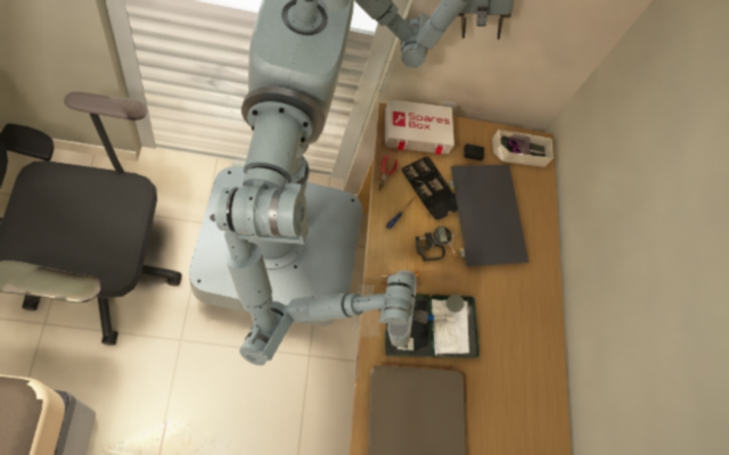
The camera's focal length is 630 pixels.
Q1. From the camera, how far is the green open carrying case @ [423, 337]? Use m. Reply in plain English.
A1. From the lens, the green open carrying case @ [423, 337] is about 1.75 m away.

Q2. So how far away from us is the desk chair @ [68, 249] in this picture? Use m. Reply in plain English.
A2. The estimated depth of the desk chair @ [68, 249] from the camera is 1.98 m.

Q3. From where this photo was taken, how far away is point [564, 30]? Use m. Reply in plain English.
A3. The distance from the camera to point [564, 30] is 1.79 m.

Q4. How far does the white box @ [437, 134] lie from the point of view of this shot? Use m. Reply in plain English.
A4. The distance from the camera to the white box @ [437, 134] comes out to 1.97 m.

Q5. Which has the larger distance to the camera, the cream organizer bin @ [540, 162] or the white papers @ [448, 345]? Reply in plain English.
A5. Looking at the cream organizer bin @ [540, 162] and the white papers @ [448, 345], the one further back is the cream organizer bin.

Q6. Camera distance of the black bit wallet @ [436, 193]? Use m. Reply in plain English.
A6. Seen from the camera, the black bit wallet @ [436, 193] lies at a depth of 1.95 m.

